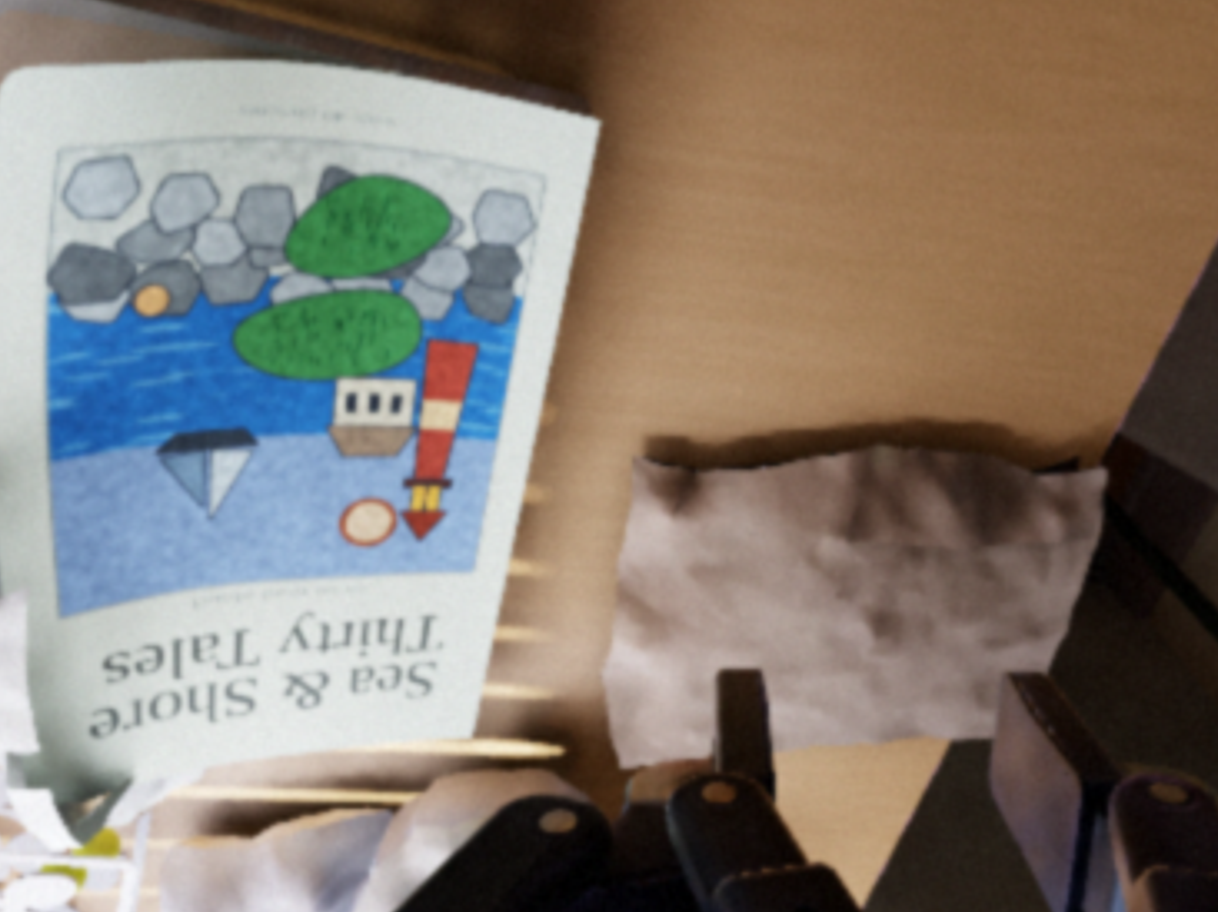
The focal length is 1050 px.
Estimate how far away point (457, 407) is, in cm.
27.2
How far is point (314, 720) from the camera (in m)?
0.32
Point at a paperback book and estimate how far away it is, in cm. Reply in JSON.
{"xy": [234, 251], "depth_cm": 22.1}
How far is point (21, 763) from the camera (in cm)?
27.8
